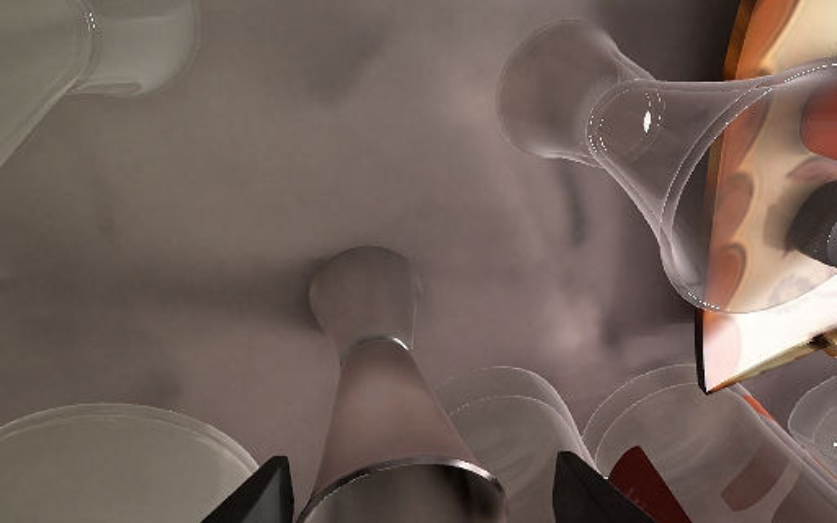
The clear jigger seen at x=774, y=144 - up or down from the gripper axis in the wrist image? Camera frame says up.
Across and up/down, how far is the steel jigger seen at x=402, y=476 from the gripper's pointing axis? The in-plane displacement from the gripper axis to the steel jigger seen at x=402, y=476 amounts to 5 mm to the left and 19 mm down.
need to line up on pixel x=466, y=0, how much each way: That's 13 mm to the right and 93 mm up.
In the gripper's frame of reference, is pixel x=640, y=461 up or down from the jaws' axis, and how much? For the arm to point straight at pixel x=640, y=461, its up/down shift in the gripper's frame is 67 mm down.
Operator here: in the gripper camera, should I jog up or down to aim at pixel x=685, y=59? That's a move up.
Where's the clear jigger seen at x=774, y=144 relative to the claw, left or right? Right.
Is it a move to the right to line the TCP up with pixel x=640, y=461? yep
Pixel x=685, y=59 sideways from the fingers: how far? Just about 82 mm to the right.
